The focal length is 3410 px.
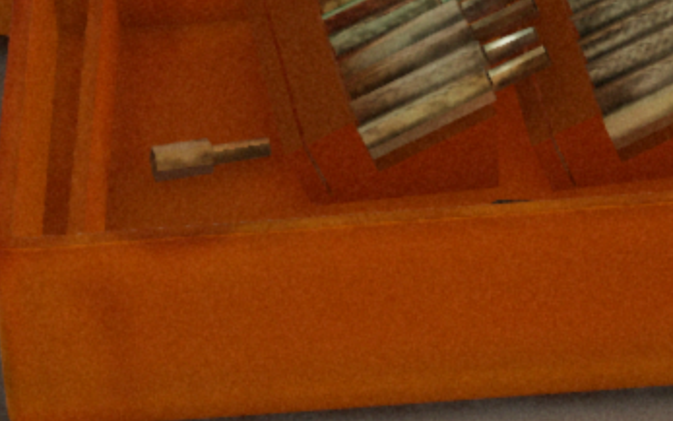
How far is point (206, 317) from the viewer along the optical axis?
0.302m

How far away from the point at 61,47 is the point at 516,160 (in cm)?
6.0

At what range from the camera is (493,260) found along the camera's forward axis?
302mm

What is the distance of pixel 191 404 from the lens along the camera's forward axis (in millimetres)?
306

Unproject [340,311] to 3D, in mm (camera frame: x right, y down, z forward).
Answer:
(0, 9, 303)

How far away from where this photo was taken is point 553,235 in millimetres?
301

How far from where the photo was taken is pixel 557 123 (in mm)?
338

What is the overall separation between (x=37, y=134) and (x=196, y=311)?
0.046m

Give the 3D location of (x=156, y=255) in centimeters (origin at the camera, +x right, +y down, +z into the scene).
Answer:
(-1.6, 0.4, 30.0)

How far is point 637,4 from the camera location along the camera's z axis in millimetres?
360

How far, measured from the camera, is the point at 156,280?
0.987ft

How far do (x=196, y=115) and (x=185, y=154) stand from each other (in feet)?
0.052

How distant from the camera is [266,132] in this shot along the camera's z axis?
355mm

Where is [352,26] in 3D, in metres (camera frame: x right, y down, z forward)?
(0.002, -0.020, 0.361)

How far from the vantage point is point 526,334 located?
0.999 feet
